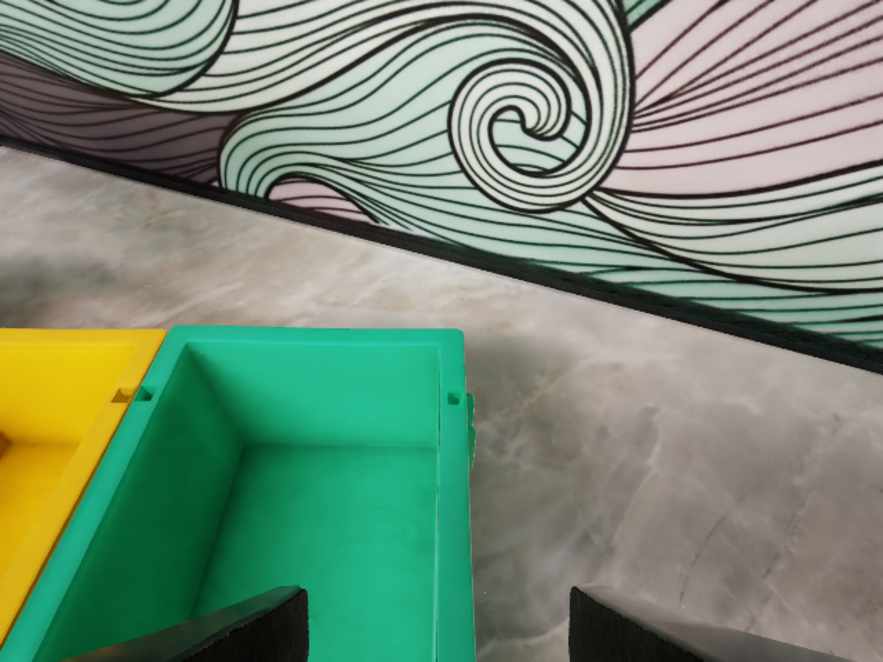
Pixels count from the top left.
- Report the depth value at the point at 382,392. Tell me briefly.
- About 22.0 cm from the camera.
- Q: in the gripper frame, how should the end effector translate to align with the point at 872,330? Reply in plain English.
- Needs 27.3 cm to the right and 3.9 cm up to point at the point at 872,330.
- how much do we shift the wrist sideways to center the fingers on the point at 382,392
Tell me briefly.
- Should be 2.5 cm to the left.
